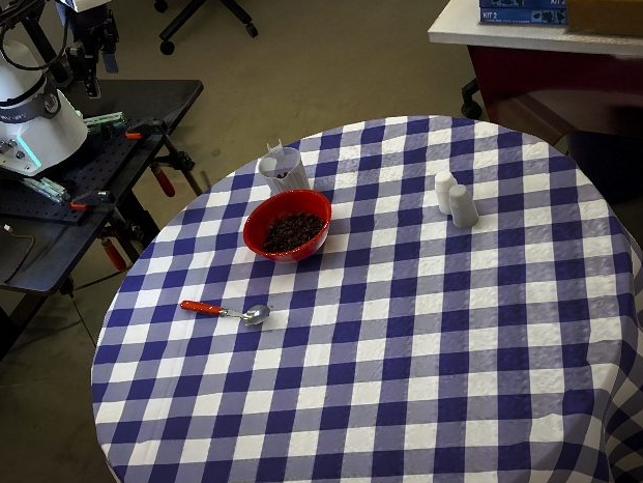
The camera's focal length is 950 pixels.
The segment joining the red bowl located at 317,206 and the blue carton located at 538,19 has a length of 2 feet.
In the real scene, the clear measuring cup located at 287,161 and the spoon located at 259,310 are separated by 1 foot, point to point.
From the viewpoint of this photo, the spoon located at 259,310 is 5 feet away.
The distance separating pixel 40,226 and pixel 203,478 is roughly 2 feet.
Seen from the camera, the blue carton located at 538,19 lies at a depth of 6 feet.
